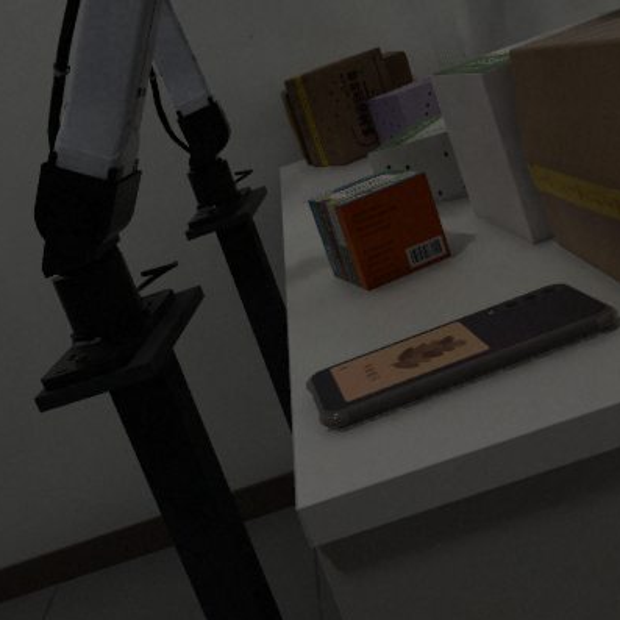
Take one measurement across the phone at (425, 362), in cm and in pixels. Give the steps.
Real size: about 16.4 cm
Edge pixels: (315, 404), (596, 299)
Size in the image = sqrt((596 - 315)^2 + (404 - 299)^2) = 300 px
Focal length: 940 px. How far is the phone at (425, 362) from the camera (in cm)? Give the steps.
Depth = focal length * real size / size in the image = 940 * 16.4 / 300 = 51.4 cm
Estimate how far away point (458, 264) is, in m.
0.725
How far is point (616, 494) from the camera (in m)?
0.437
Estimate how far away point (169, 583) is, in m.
1.914
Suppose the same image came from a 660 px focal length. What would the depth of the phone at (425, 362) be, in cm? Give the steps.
Depth = focal length * real size / size in the image = 660 * 16.4 / 300 = 36.1 cm
